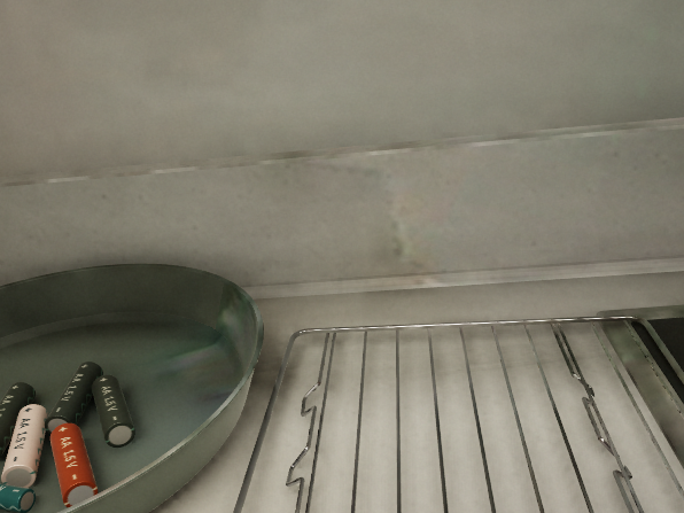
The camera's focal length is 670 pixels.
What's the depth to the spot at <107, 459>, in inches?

12.7 inches

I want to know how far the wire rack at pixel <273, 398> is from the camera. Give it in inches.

13.3 inches

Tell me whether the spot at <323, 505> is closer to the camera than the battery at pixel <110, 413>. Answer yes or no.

yes

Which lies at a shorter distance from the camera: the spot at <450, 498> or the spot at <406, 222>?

the spot at <450, 498>

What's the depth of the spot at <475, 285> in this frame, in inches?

17.8 inches

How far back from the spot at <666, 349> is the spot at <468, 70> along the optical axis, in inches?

3.0 inches

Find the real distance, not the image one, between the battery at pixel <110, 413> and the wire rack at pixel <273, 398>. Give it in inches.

3.2 inches

